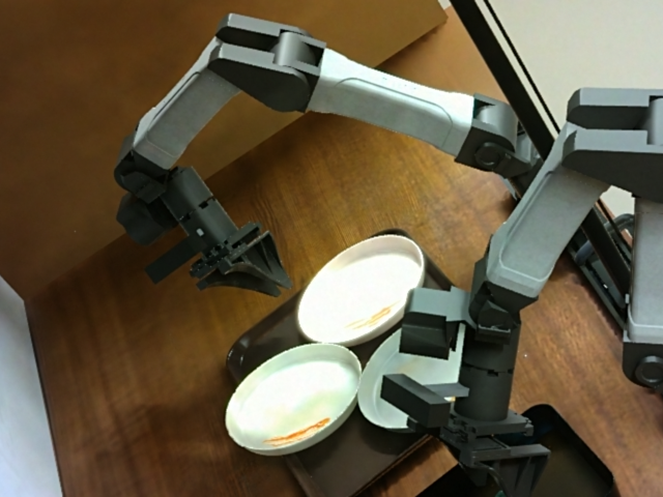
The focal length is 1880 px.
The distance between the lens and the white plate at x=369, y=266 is 2.50 m.
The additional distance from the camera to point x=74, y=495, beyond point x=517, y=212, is 0.69 m.
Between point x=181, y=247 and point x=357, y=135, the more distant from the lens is point x=357, y=135.
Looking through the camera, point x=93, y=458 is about 2.54 m away.
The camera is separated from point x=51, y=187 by 2.83 m.
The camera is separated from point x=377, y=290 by 2.46 m.
